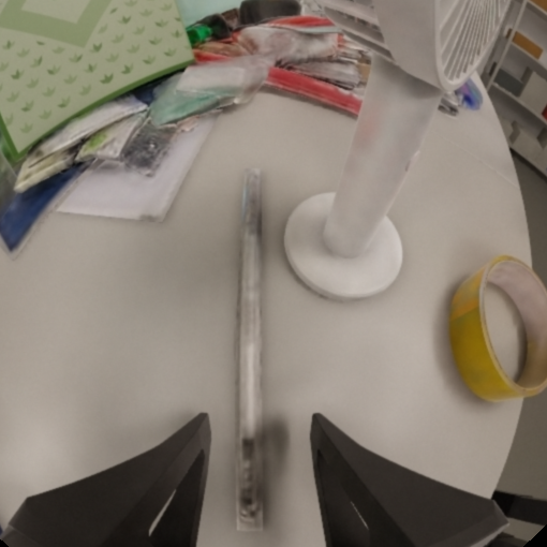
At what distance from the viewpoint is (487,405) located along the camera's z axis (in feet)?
0.38

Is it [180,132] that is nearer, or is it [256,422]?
[256,422]

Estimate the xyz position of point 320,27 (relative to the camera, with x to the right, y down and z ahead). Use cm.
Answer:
(5.0, -24.8, 18.7)

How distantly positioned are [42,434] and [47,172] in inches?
7.57

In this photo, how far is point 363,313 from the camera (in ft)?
0.46

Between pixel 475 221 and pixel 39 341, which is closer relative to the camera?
pixel 39 341

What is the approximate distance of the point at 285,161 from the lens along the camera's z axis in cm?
18.6

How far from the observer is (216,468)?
10.2 cm

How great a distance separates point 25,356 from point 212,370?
0.418 ft

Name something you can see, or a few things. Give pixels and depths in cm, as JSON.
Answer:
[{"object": "dark grey sachet", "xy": [156, 141], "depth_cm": 18.3}, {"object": "long thin wrapped straw", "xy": [248, 411], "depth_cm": 10.9}, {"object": "white desk fan", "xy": [411, 0], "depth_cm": 2.2}]

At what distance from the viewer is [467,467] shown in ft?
0.32

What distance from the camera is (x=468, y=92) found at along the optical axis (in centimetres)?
26.8

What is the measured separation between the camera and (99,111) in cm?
17.4

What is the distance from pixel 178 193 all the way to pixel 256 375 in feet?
0.42

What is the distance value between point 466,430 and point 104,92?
0.38m

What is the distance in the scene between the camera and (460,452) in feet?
0.34

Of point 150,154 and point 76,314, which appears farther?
point 150,154

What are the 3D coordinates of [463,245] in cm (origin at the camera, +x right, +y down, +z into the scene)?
(14.1, -1.8, 16.3)
